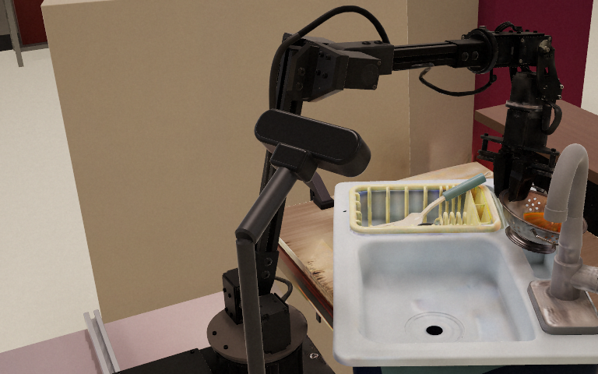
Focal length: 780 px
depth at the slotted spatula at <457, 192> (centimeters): 103.2
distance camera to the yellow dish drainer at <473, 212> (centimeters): 99.3
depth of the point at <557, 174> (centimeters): 69.1
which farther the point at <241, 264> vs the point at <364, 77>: point at <364, 77>
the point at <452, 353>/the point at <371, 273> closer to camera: point at <452, 353>
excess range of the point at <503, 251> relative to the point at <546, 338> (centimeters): 15.2
